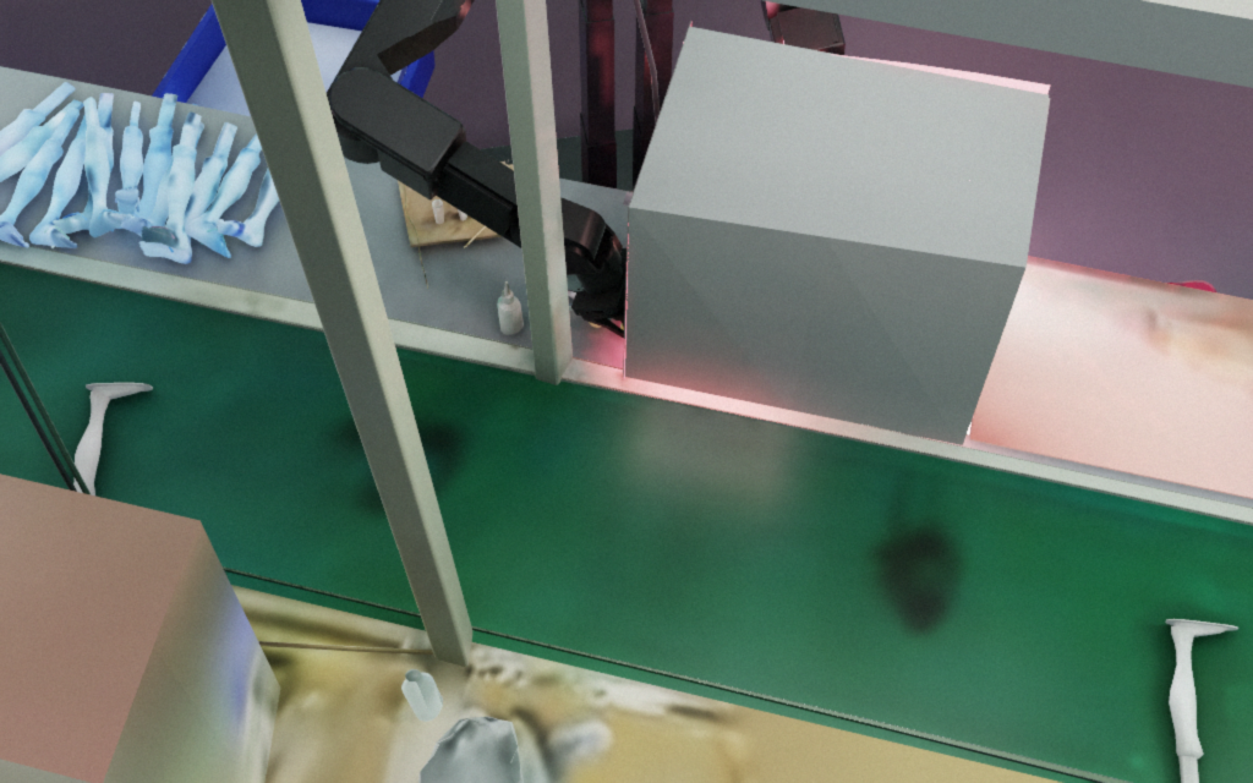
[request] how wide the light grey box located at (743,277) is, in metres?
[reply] Around 0.45 m.
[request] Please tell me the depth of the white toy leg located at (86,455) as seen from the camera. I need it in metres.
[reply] Around 1.97 m.
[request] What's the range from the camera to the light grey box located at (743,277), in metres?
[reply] Around 1.81 m.
